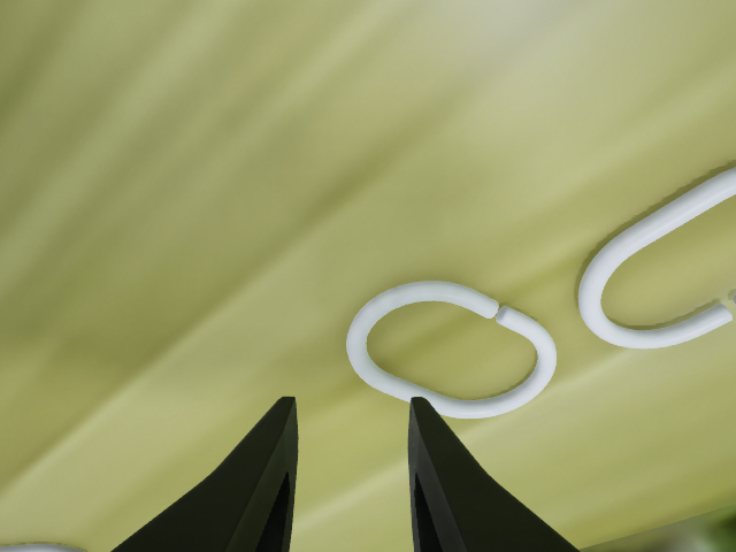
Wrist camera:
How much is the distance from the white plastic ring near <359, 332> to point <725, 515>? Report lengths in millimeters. 155
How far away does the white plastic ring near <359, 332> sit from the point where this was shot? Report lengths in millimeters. 128
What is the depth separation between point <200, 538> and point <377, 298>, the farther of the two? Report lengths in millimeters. 61
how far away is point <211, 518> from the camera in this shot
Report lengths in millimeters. 66
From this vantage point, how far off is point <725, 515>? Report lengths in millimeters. 187
